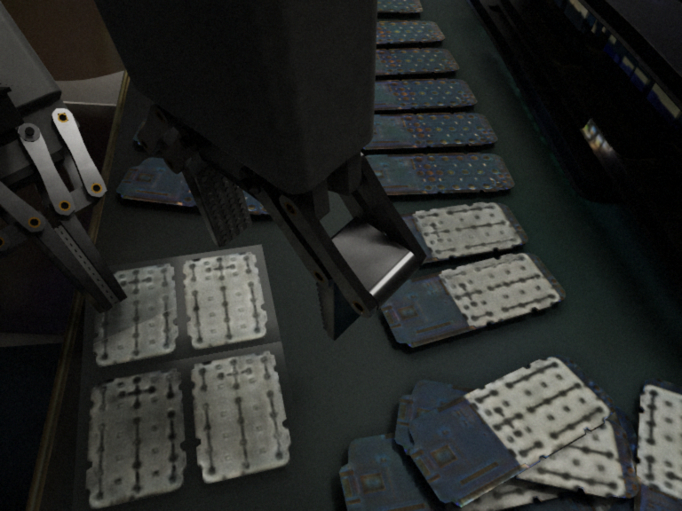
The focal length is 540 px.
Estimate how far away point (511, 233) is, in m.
0.39
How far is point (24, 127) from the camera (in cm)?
29.7
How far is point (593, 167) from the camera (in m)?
0.44
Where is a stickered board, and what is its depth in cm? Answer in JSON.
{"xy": [530, 418], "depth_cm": 29.6}
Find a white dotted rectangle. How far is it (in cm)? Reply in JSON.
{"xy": [116, 446], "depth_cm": 28.1}
